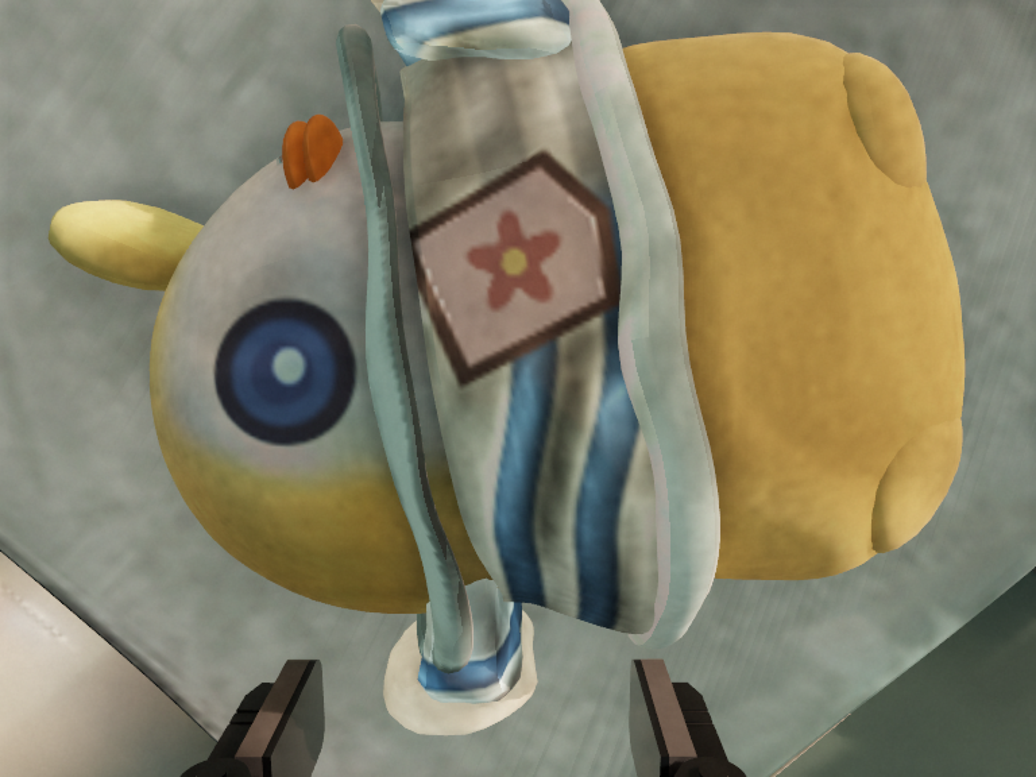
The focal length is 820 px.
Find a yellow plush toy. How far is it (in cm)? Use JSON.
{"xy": [524, 367], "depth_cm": 12.0}
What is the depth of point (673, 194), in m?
0.13
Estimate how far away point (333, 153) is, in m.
0.14
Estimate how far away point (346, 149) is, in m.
0.14
